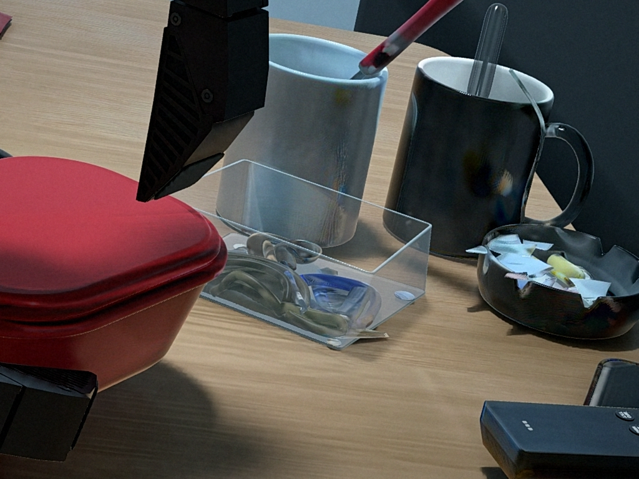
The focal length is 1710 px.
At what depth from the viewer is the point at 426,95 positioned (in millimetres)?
929

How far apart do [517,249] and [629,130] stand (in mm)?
527

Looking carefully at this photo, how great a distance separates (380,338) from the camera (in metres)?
0.83

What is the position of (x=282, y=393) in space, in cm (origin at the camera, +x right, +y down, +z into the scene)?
(-1.6, 6.8, 75.6)

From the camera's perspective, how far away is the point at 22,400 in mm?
577

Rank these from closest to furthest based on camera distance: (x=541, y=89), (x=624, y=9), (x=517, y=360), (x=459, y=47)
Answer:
(x=517, y=360)
(x=541, y=89)
(x=459, y=47)
(x=624, y=9)

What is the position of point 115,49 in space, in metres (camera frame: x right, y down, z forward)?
(-0.142, -0.132, 1.188)

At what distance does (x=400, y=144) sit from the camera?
95.6cm

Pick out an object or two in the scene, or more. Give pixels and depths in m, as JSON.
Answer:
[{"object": "knife", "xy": [374, 60], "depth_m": 0.898}]

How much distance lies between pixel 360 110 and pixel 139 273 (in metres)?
0.27

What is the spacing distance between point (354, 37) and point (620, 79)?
0.32 metres

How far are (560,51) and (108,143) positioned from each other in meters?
0.71

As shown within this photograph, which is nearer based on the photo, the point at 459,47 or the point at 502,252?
the point at 502,252

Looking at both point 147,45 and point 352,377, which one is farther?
point 147,45

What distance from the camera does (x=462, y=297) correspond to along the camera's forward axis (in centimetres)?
89.9

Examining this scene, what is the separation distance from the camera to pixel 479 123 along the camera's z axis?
916mm

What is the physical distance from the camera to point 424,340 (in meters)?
0.84

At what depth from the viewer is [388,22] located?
1.88 metres
